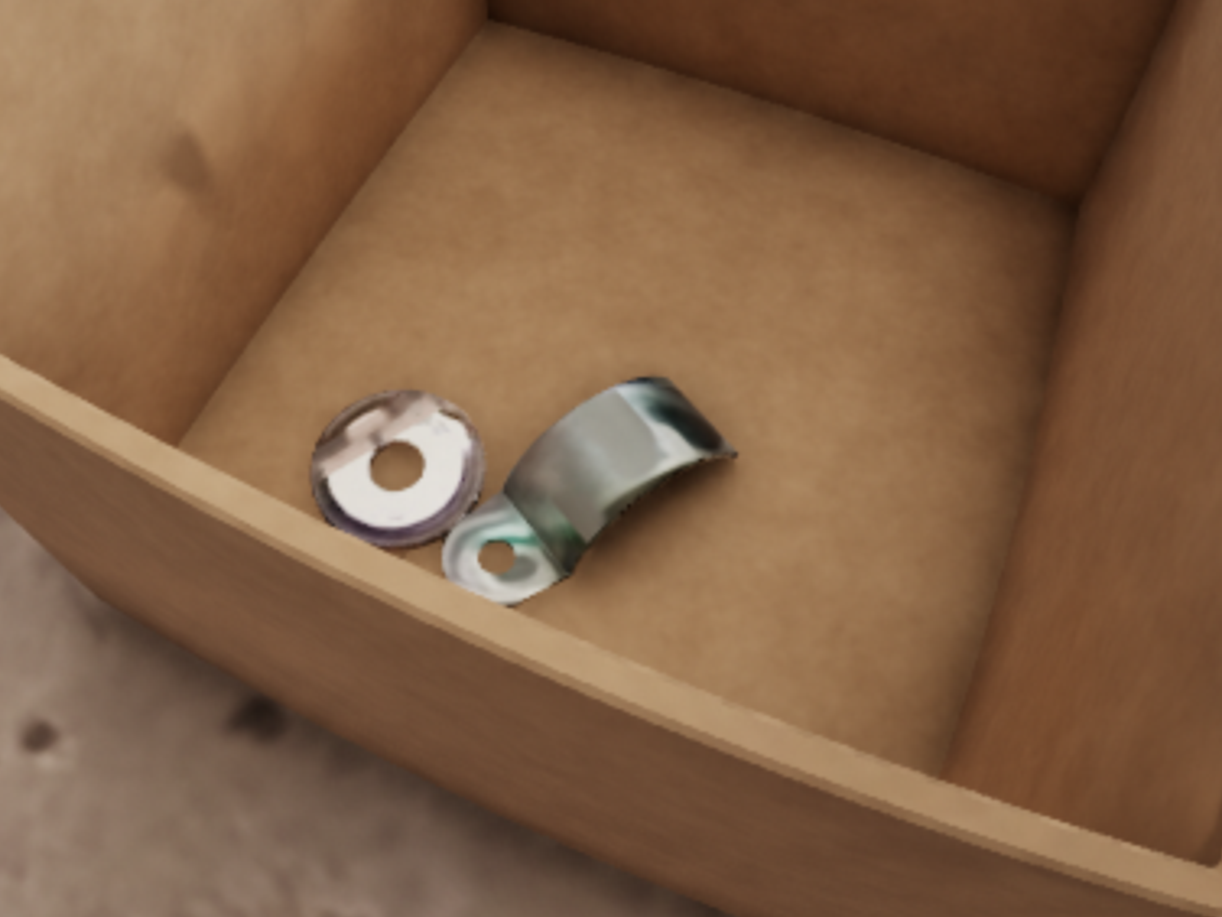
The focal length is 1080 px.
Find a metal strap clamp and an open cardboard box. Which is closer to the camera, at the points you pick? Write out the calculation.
Metal strap clamp: at (632, 427), depth ≈ 23.0 cm
Open cardboard box: at (440, 108), depth ≈ 31.3 cm
Comparison: 23.0 < 31.3
Closer to the camera: metal strap clamp
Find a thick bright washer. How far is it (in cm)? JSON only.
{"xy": [437, 492], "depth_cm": 23.9}
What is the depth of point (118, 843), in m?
0.21
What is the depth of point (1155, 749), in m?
0.10
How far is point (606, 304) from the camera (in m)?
0.27
